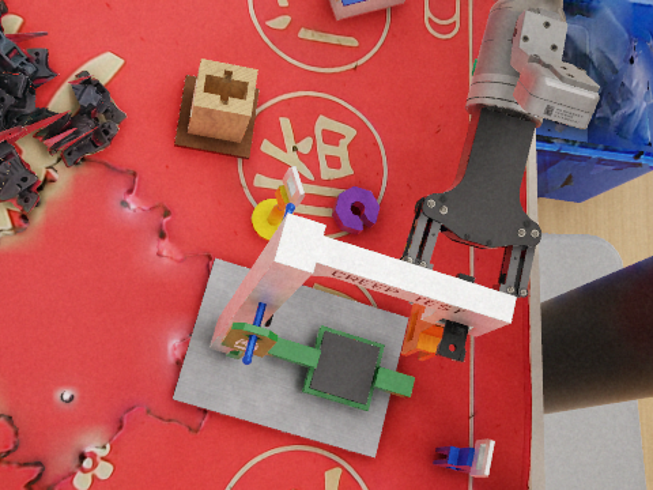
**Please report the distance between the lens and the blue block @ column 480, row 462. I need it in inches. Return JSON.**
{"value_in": 31.8}

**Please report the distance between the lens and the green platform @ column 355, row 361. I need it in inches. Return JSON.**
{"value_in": 33.5}

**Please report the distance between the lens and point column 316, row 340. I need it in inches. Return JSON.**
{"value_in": 33.6}

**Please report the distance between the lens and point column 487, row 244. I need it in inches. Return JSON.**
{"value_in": 27.5}

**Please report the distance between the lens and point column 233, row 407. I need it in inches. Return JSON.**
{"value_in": 33.1}

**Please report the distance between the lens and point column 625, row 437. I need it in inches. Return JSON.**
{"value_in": 59.1}

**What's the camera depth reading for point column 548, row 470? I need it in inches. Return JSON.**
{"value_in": 57.6}

